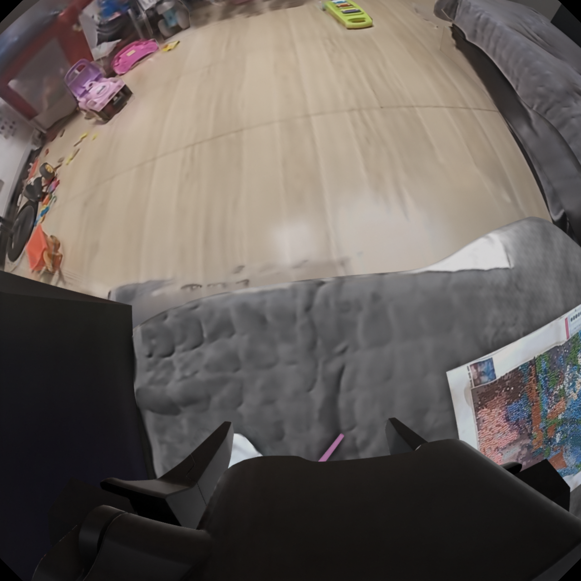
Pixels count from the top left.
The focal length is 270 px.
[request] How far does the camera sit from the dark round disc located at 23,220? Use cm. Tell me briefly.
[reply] It's 102.1 centimeters away.
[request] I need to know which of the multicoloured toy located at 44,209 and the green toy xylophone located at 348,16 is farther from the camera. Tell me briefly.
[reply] The farther one is the multicoloured toy.
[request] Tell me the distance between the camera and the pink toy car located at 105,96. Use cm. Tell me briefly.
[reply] Its depth is about 94.5 centimeters.
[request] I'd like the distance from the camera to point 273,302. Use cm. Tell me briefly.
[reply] Roughly 33.6 centimeters from the viewpoint.
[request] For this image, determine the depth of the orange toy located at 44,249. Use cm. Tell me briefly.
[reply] It's 79.3 centimeters away.
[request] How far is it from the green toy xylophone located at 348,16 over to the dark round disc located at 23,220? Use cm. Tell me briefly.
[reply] I'd say 209.2 centimeters.
